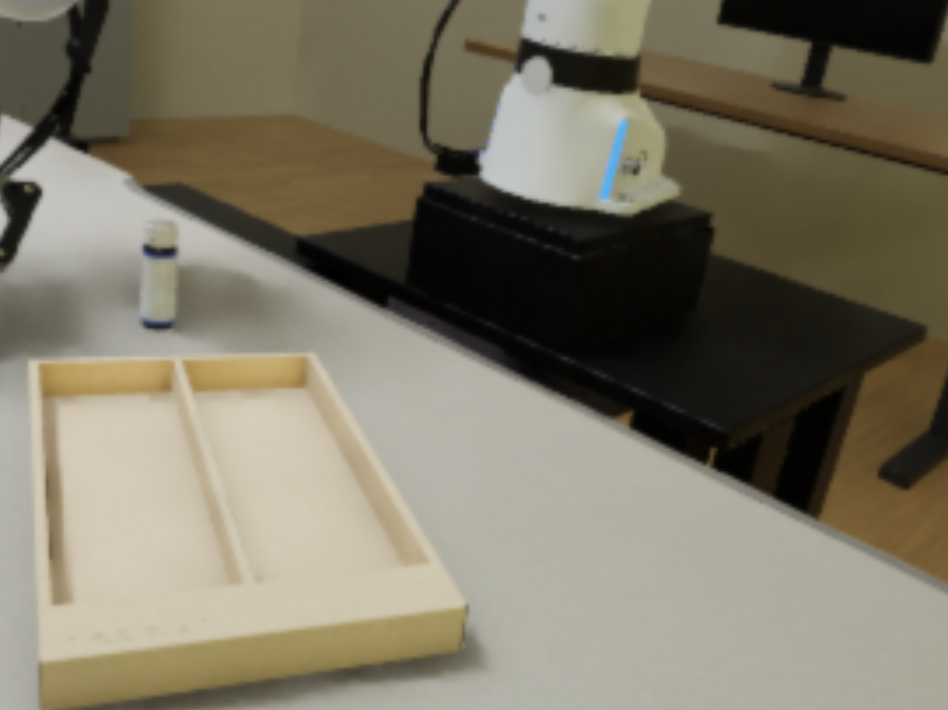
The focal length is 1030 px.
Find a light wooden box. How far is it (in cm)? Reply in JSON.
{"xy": [274, 522], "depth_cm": 54.0}
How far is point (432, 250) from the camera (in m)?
1.041
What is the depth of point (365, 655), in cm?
44.7
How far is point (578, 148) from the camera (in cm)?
95.0
